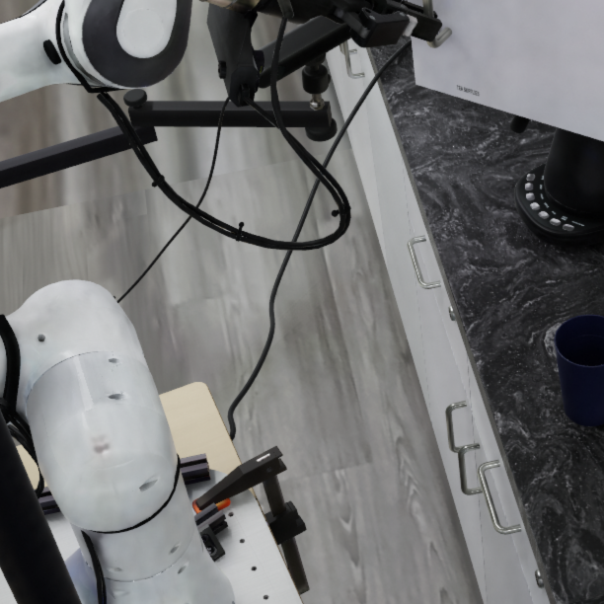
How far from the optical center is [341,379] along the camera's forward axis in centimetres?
283.8

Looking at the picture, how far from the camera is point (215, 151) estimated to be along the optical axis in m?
1.61

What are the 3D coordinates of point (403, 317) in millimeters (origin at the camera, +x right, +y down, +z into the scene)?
(208, 32, 2760)

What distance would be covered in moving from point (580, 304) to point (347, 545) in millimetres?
984

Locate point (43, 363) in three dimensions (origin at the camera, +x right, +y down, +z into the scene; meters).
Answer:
(-0.215, 0.051, 1.141)

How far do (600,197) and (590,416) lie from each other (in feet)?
1.11

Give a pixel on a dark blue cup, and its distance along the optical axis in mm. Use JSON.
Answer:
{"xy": [580, 352], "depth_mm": 1577}

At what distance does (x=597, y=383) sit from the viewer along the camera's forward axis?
59.41 inches

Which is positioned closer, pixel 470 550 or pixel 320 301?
pixel 470 550

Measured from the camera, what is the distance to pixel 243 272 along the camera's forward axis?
311.0 cm

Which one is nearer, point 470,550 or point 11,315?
point 11,315

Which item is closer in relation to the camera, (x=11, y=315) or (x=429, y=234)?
(x=11, y=315)

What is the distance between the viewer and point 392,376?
9.265ft

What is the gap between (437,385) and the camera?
232.3cm

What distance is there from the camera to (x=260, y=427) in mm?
2778

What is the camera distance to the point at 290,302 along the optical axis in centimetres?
302.1

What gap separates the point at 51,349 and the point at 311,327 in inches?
72.08

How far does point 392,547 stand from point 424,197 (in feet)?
2.86
